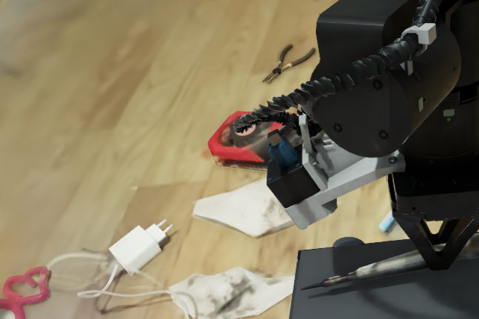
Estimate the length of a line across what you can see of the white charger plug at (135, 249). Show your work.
Real size ≈ 7.6 cm
Opposite edges: (120, 263), (160, 229)
Size in pixels = √((160 - 120)² + (263 - 229)²) = 52 px
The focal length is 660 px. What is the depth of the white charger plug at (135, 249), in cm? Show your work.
Depth = focal length × real size / size in pixels = 660 × 7.6 / 52 = 96.5 cm
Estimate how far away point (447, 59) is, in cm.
32.8
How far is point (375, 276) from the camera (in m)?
0.496
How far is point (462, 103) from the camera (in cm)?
38.1
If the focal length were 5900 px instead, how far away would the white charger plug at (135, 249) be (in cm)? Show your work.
Depth = focal length × real size / size in pixels = 5900 × 7.6 / 52 = 862.3 cm
